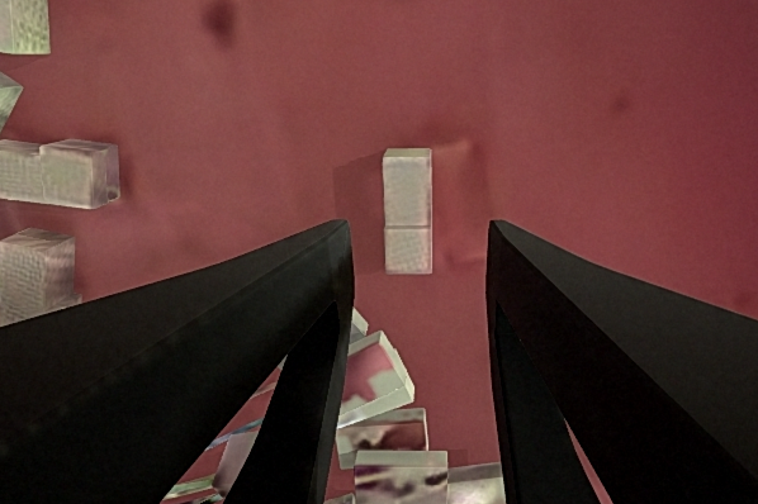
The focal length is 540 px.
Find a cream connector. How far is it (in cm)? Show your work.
Position in the image: (412, 250)
Endpoints: (406, 148), (409, 274)
Size in the image = √((409 - 406)² + (274 - 148)²) = 126 px
Physical size ≈ 2.6 cm
Distance = focal length × physical size / size in the image = 540 × 2.6 / 126 = 11.1 cm
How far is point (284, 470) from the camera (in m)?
0.07
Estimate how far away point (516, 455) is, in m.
0.07
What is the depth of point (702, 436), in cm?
2.2
